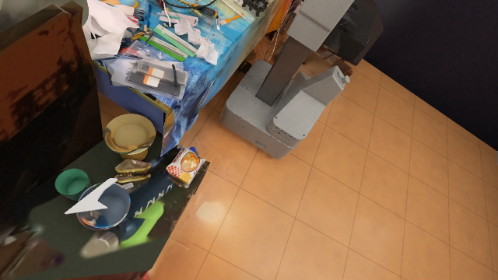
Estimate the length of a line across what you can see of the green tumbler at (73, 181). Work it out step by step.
Actual span ≈ 9.6 cm
Edges: (62, 194), (83, 171)
Apparent span = √((83 − 62)² + (194 − 171)²) = 31 px
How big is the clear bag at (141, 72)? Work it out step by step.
Actual span ≈ 25.2 cm
Edges: (105, 64), (186, 82)
Apparent span = √((186 − 105)² + (82 − 64)²) = 83 px
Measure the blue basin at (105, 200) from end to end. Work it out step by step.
Actual span ≈ 14.8 cm
Edges: (85, 191), (119, 222)
Apparent span = √((119 − 85)² + (222 − 191)²) = 46 px
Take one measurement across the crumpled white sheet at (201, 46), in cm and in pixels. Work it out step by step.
Actual span ≈ 19.5 cm
Edges: (177, 23), (216, 60)
Apparent span = √((216 − 177)² + (60 − 23)²) = 54 px
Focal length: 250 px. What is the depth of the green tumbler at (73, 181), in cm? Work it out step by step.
Distance from the camera = focal length × actual span ÷ apparent span = 250 × 9.6 ÷ 31 = 77.4 cm
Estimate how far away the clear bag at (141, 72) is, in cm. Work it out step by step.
Distance from the camera = focal length × actual span ÷ apparent span = 250 × 25.2 ÷ 83 = 75.9 cm
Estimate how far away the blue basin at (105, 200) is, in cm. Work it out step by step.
Distance from the camera = focal length × actual span ÷ apparent span = 250 × 14.8 ÷ 46 = 80.4 cm
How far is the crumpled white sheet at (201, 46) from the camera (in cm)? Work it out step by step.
Distance from the camera = focal length × actual span ÷ apparent span = 250 × 19.5 ÷ 54 = 90.3 cm
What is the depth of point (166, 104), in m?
0.770
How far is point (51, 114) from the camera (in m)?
0.699
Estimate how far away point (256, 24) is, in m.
1.126
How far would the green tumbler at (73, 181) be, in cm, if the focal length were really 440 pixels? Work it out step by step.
Distance from the camera = focal length × actual span ÷ apparent span = 440 × 9.6 ÷ 31 = 136.3 cm
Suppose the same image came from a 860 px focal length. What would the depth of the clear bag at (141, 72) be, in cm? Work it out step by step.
Distance from the camera = focal length × actual span ÷ apparent span = 860 × 25.2 ÷ 83 = 261.1 cm
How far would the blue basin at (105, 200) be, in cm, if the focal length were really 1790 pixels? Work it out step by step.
Distance from the camera = focal length × actual span ÷ apparent span = 1790 × 14.8 ÷ 46 = 575.9 cm
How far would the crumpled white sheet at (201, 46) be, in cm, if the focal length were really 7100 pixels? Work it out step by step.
Distance from the camera = focal length × actual span ÷ apparent span = 7100 × 19.5 ÷ 54 = 2563.9 cm
